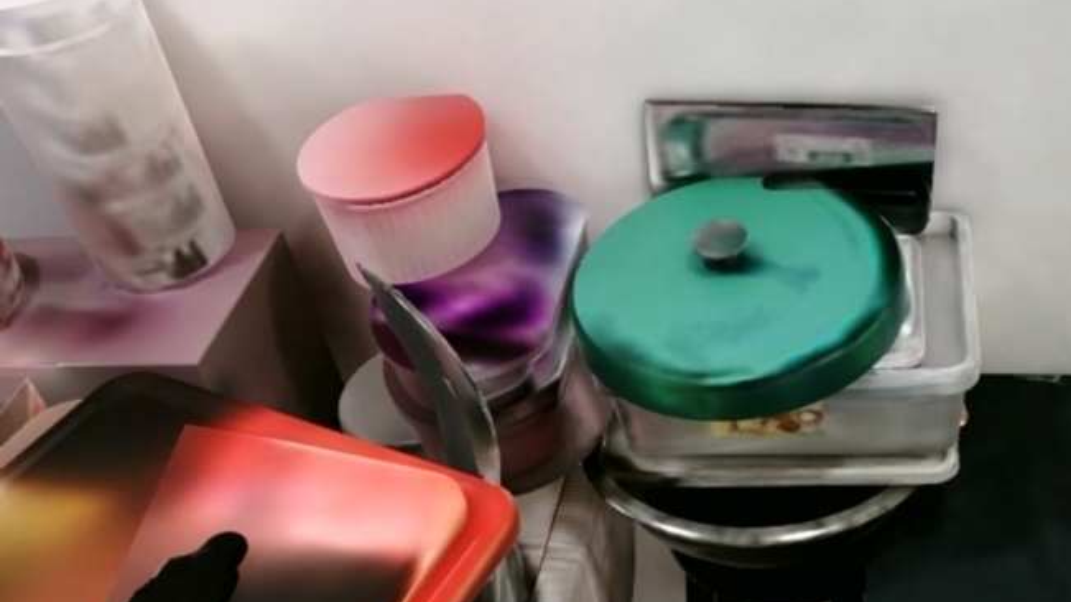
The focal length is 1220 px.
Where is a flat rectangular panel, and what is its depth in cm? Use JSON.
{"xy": [760, 138], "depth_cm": 141.0}
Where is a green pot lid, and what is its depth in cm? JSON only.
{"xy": [680, 336], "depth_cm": 126.5}
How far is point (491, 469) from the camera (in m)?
1.181
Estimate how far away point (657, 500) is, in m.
1.547
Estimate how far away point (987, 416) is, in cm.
156.0
